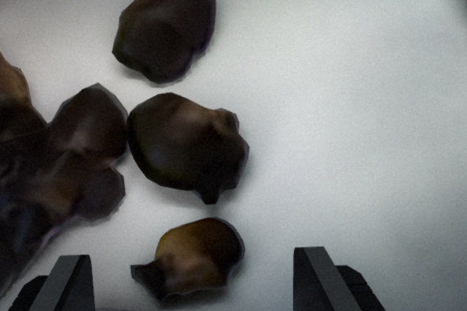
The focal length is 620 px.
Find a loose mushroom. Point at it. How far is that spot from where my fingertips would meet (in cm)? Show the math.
Where the fingertips would meet: at (193, 293), depth ≈ 15.2 cm
Loose mushroom: at (204, 268), depth ≈ 19.5 cm
Ahead = object depth - fingertip depth = 19.5 - 15.2 = 4.3 cm
Right of the fingertips ≈ 0.3 cm
Down from the fingertips ≈ 0.1 cm
Straight-line distance = √(ahead² + right² + down²) = √(4.3² + 0.3² + 0.1²) = 4.3 cm
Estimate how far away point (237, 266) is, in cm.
20.6
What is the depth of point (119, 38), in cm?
23.0
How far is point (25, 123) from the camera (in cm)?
21.8
